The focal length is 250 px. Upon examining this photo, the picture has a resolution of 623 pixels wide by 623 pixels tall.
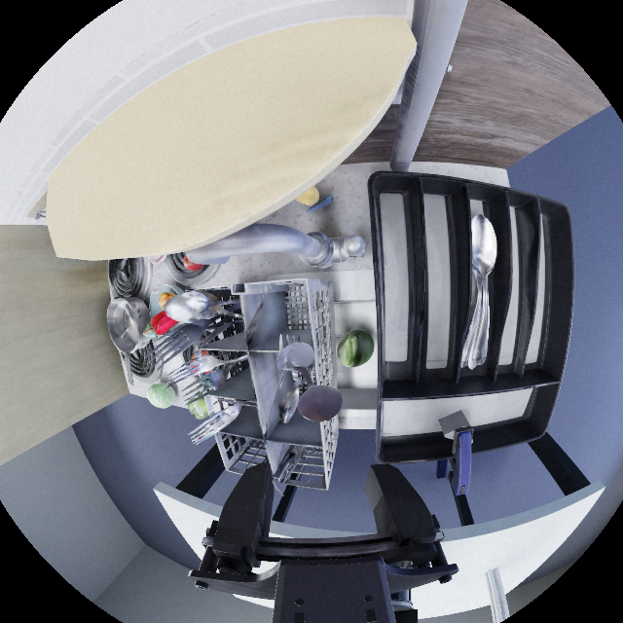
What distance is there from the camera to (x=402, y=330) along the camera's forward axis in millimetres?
322

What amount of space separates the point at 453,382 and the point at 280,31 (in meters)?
0.408

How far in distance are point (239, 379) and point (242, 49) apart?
13.58 inches

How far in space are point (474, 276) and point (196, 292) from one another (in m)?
0.347

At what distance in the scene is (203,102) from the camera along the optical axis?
0.316 feet

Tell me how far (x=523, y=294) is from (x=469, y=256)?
0.419 feet

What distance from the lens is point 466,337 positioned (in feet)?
0.963

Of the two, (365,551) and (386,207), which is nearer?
(365,551)

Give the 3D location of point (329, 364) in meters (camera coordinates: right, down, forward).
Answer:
(0.022, 0.065, 0.300)

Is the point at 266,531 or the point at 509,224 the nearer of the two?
the point at 266,531

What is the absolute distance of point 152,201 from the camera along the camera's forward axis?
0.112 meters

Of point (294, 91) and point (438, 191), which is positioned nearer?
point (294, 91)

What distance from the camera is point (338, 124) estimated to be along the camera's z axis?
0.086 meters

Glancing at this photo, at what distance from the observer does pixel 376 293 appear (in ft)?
0.899

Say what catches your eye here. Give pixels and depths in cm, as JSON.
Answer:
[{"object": "silver spoon", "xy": [481, 264], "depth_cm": 26.8}, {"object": "black cutlery tray", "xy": [417, 344], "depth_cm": 30.9}, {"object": "silver saucepan", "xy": [127, 321], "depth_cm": 42.1}, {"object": "silver fork", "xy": [228, 412], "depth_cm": 28.4}]

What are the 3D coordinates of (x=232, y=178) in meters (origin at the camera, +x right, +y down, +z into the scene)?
(-0.036, -0.061, 0.100)

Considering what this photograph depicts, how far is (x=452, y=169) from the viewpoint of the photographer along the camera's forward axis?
0.273 m

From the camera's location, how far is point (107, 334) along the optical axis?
43.4cm
